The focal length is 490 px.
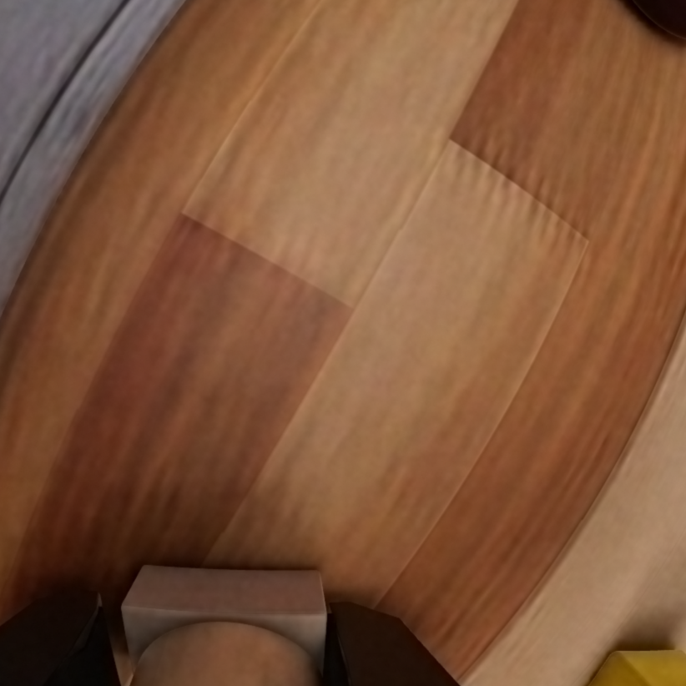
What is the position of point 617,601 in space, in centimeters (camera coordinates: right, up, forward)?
(6.3, -5.6, 8.6)

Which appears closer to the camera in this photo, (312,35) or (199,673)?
(199,673)

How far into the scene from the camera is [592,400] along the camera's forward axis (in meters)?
0.08

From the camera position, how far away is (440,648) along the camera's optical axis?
0.265 ft

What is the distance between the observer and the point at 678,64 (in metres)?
0.08

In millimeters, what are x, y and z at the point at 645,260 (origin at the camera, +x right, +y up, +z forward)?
(58, 15, 80)

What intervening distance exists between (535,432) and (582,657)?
0.06 metres

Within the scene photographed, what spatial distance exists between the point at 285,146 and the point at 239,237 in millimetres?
16

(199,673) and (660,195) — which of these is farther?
(660,195)

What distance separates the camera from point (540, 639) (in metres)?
0.08

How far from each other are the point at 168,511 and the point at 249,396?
0.02 meters

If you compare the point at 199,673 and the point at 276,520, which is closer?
the point at 199,673

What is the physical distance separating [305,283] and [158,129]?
0.03 meters

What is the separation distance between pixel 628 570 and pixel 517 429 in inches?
1.91

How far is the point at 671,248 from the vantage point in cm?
8.1

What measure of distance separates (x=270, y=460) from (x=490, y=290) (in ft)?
0.14

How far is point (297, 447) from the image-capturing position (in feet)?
0.24

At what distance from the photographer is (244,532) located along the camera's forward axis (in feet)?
0.24

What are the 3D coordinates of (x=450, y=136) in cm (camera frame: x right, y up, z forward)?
(1.8, 3.3, 7.3)

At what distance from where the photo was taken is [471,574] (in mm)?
80

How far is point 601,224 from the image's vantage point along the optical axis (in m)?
0.08
